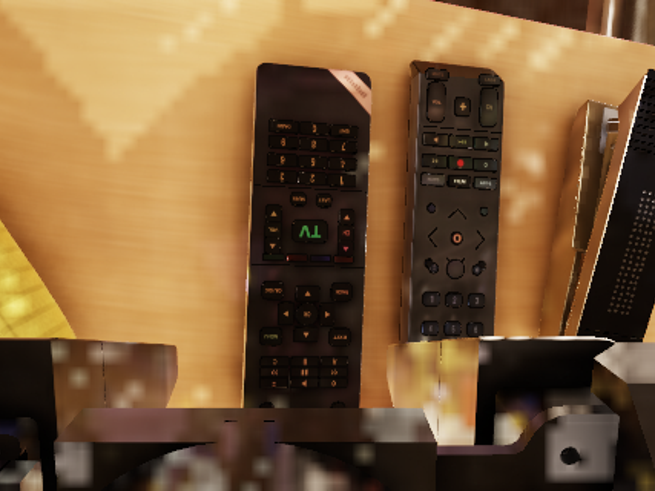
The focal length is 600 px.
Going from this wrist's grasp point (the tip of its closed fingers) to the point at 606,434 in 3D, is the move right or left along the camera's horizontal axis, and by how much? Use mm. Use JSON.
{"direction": "right", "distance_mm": 57}

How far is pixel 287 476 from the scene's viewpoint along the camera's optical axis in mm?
69

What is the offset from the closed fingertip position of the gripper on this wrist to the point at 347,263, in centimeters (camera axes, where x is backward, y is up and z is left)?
(-8.8, 2.6, -2.3)

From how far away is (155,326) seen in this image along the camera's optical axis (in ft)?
0.91

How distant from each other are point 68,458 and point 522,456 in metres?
0.07

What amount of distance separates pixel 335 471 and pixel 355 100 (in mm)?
221

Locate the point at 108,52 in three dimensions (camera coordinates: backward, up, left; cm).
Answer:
(-27.4, 8.8, 10.0)

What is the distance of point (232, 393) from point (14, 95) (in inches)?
6.59

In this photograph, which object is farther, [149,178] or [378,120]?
[378,120]

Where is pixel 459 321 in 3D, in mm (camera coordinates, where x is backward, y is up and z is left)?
(-292, -36, -63)

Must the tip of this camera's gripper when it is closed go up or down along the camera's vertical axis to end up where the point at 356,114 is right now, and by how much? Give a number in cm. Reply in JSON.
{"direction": "up", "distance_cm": 9.3}

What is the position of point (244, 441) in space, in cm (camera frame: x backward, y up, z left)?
(-7.6, -2.5, 1.0)

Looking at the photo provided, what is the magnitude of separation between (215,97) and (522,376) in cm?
21.5

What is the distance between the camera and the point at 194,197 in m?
0.28

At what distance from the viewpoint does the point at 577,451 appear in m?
0.10

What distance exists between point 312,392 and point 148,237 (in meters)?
0.10

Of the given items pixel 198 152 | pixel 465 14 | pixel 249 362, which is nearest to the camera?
pixel 249 362

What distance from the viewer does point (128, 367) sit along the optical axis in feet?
0.47

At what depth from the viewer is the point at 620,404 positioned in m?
0.09

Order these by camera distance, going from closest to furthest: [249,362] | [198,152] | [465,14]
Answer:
1. [249,362]
2. [198,152]
3. [465,14]

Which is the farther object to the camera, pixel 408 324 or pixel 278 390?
pixel 408 324

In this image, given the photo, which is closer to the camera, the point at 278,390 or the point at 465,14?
the point at 278,390

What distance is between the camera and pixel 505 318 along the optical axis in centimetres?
31.6

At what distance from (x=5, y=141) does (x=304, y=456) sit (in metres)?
0.25

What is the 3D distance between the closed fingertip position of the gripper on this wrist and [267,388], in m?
0.09

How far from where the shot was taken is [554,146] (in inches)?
12.69

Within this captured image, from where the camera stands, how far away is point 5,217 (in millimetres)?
264
